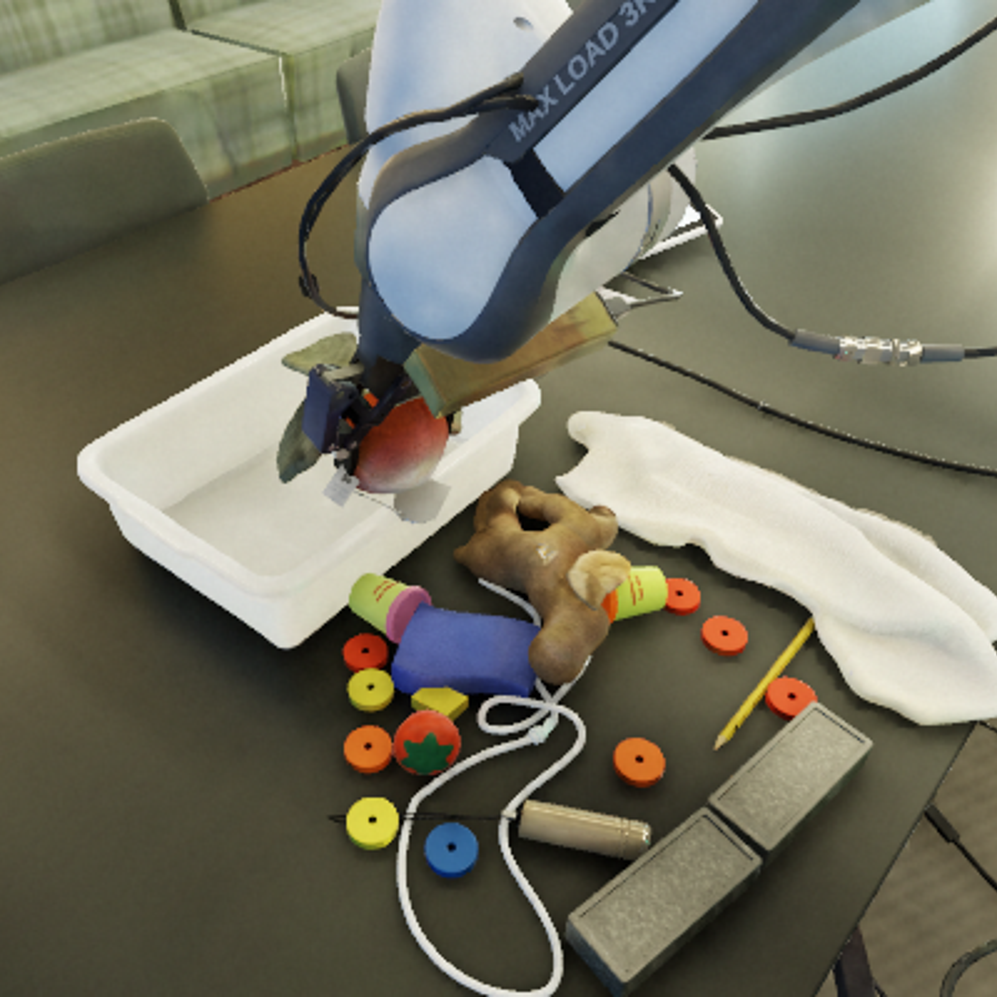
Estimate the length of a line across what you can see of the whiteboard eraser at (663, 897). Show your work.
True size ≈ 12.8 cm
Opposite edges: (587, 964), (737, 835)
Size in the image = √((737 − 587)² + (964 − 835)²) = 198 px
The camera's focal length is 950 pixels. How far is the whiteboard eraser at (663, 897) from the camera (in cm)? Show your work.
Distance = focal length × true size ÷ size in the image = 950 × 12.8 ÷ 198 = 61.4 cm
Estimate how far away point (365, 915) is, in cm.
61.3
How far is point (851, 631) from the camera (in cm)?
75.0
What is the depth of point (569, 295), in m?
0.421
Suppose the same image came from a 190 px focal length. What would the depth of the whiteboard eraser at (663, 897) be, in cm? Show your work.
Distance = focal length × true size ÷ size in the image = 190 × 12.8 ÷ 198 = 12.3 cm
